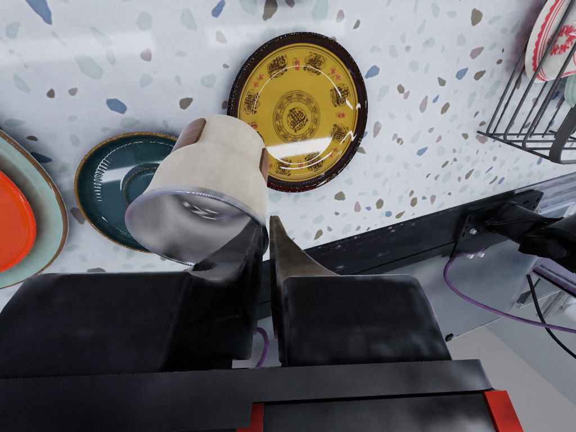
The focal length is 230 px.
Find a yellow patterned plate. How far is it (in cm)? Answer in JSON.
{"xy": [321, 130], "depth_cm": 26.6}
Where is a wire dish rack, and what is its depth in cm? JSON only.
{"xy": [566, 129], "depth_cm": 23.9}
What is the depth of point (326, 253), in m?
0.382
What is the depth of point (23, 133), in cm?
20.0
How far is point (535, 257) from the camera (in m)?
0.628
